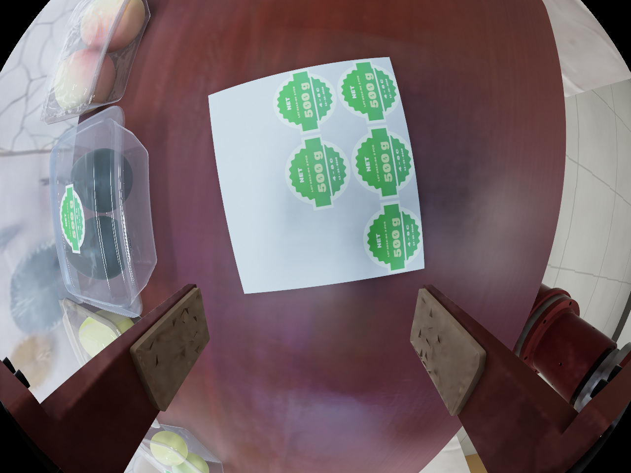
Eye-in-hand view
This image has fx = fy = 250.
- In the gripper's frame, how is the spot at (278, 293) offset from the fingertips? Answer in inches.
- left: 1.2 inches; down: 1.9 inches; forward: 4.8 inches
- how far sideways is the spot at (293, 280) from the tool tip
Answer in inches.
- left: 0.6 inches
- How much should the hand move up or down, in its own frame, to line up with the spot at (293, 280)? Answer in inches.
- down: 1.3 inches
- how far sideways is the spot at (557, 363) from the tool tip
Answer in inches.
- right: 12.1 inches
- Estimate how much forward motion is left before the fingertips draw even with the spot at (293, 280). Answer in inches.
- ~4.6 inches
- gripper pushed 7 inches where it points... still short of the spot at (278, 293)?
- no
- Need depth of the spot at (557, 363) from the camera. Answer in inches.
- ~6.6 inches
